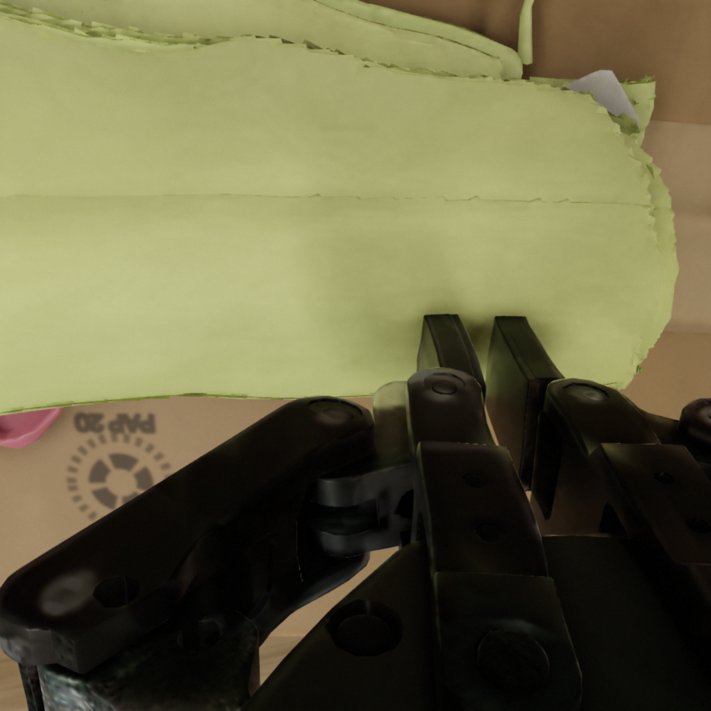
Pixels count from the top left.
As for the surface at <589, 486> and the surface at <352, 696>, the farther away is the surface at <589, 486>.
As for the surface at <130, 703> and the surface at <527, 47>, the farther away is the surface at <527, 47>.
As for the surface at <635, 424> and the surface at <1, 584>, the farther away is the surface at <1, 584>.
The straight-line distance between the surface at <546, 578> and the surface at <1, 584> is 29 cm.
